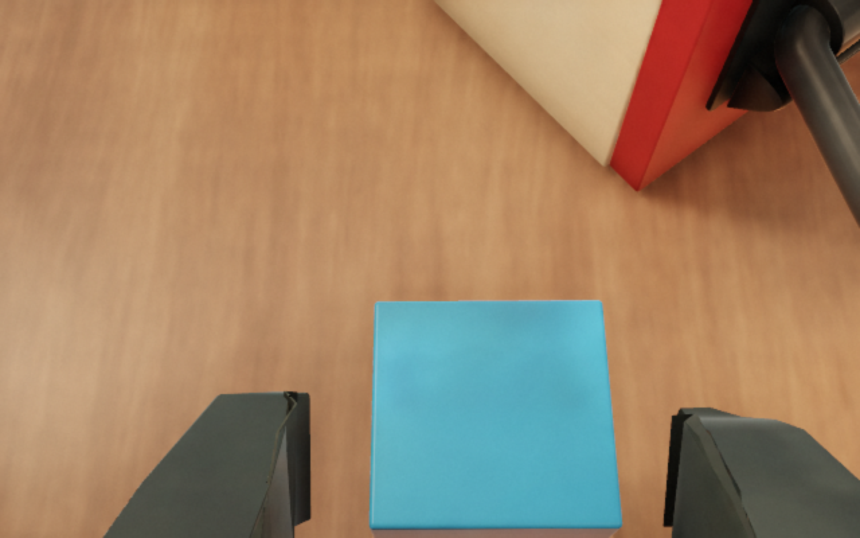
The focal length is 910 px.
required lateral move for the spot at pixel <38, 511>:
left
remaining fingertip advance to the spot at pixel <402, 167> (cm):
8
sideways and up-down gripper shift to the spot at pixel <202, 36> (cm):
left 6 / up 2
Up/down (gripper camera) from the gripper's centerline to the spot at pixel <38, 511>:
down
